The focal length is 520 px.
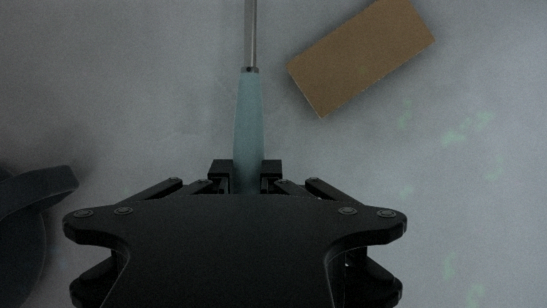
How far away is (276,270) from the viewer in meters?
0.106

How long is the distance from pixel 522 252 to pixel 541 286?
0.062ft

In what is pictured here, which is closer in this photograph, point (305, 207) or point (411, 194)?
point (305, 207)

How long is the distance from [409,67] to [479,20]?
0.039 m

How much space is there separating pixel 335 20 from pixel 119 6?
107 mm

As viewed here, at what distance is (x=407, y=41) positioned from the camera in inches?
8.78

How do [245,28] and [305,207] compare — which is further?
[245,28]

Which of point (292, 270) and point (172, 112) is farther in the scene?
point (172, 112)

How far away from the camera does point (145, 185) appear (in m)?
0.263

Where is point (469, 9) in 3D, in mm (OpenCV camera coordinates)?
(93, -69, 247)

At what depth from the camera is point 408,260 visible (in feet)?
0.842

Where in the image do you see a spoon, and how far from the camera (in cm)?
(251,168), 19.8 cm

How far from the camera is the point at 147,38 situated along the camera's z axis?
0.847 feet

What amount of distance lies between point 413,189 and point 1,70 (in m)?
0.216

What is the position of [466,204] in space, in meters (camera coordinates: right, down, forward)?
(0.094, 0.025, 0.253)

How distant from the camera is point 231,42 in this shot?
255 millimetres

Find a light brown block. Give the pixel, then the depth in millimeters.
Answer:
(362,36), 224 millimeters

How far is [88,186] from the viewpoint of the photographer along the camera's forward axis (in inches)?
10.45

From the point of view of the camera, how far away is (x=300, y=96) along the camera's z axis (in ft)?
0.836
